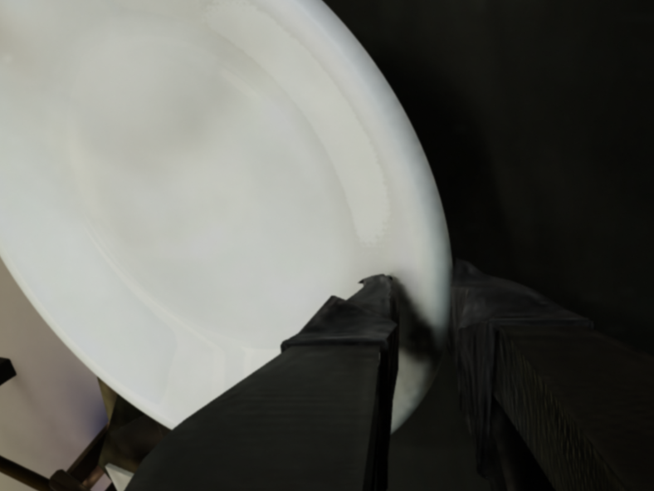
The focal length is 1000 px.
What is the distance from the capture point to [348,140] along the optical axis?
0.138 metres

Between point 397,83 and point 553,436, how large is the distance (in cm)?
11.2

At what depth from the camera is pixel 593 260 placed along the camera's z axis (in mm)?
186

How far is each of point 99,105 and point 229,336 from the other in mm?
46

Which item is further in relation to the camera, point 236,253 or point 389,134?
point 236,253

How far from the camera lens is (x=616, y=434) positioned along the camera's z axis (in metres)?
0.084

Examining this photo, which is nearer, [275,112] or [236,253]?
[275,112]

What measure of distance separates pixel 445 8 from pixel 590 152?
37 mm

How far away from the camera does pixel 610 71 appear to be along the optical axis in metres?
0.168

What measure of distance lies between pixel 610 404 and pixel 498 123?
0.334 ft

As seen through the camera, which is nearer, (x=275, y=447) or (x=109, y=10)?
(x=275, y=447)

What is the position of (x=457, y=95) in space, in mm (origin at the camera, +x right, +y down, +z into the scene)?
(25, -28, 189)

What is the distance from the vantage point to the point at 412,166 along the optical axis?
0.429 feet

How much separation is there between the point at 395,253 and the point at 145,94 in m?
0.050

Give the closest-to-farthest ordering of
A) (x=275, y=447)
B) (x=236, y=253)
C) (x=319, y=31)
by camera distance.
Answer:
(x=275, y=447)
(x=319, y=31)
(x=236, y=253)

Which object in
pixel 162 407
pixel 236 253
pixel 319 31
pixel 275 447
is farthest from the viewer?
pixel 162 407

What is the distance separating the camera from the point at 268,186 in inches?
6.21

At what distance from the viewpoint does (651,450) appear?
81mm

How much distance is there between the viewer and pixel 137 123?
16.7 centimetres

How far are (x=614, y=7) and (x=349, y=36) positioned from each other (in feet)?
0.186

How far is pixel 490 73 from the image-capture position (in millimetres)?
182

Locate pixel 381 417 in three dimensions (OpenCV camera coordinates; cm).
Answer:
(0.7, 2.1, 12.3)

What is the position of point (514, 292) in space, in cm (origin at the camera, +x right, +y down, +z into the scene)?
(2.4, 0.6, 12.7)
